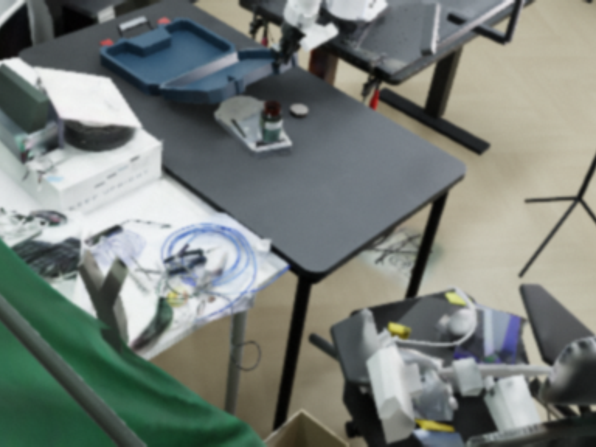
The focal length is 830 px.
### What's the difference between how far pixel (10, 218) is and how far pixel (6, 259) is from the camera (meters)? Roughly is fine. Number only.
1.1

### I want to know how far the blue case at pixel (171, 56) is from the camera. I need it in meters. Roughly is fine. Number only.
2.7

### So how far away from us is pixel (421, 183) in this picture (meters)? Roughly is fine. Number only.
2.4

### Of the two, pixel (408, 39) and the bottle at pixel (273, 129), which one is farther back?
pixel (408, 39)

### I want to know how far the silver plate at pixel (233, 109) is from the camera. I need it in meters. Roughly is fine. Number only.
2.5

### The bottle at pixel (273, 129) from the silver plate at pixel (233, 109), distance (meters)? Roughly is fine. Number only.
0.2

